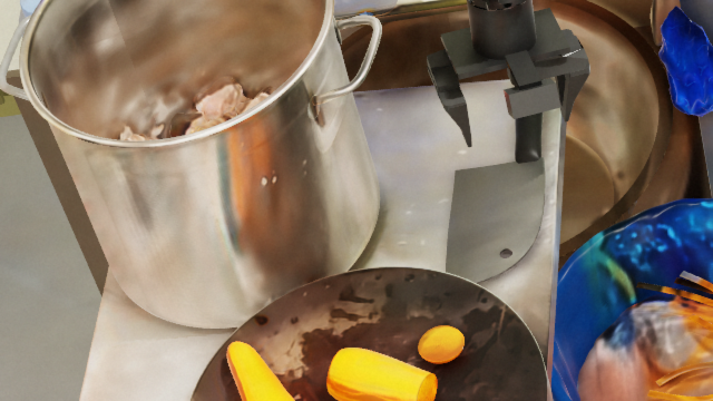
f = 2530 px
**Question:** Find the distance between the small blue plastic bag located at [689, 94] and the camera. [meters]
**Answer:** I'd estimate 2.88 meters.

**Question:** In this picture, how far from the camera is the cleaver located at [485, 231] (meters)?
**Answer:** Depth: 2.59 meters.

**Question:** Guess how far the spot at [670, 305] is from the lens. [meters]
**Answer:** 3.01 meters, roughly.

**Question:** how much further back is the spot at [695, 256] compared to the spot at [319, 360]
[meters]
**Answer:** 0.53 meters more distance.

